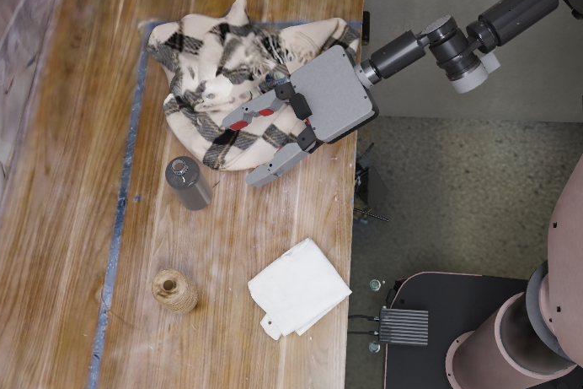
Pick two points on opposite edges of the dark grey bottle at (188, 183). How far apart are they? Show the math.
Real size ≈ 6.7 cm
Opposite edges: (174, 193), (203, 173)
Size in the image = √((203 - 174)² + (193 - 173)²) = 35 px
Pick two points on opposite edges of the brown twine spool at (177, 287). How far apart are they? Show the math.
Real size ≈ 6.7 cm
Opposite edges: (161, 304), (188, 277)
Size in the image = √((188 - 161)² + (304 - 277)²) = 38 px
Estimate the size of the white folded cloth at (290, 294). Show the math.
Real size ≈ 16.2 cm
Opposite edges: (263, 317), (330, 263)
Size in the image = √((330 - 263)² + (317 - 263)²) = 86 px
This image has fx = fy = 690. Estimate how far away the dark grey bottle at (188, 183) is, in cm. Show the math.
Distance = focal length × real size / size in the image = 690 × 6.7 / 35 = 132.1 cm
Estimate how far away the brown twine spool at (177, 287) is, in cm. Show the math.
Distance = focal length × real size / size in the image = 690 × 6.7 / 38 = 121.7 cm
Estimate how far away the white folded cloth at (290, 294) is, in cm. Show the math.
Distance = focal length × real size / size in the image = 690 × 16.2 / 86 = 130.0 cm
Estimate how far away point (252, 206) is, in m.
1.38
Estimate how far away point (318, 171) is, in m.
1.40
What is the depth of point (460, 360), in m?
1.65
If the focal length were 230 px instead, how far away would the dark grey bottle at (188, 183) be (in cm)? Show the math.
Distance = focal length × real size / size in the image = 230 × 6.7 / 35 = 44.0 cm
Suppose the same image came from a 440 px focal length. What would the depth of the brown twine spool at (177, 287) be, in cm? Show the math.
Distance = focal length × real size / size in the image = 440 × 6.7 / 38 = 77.6 cm
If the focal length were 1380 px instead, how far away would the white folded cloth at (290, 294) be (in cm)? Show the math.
Distance = focal length × real size / size in the image = 1380 × 16.2 / 86 = 260.0 cm
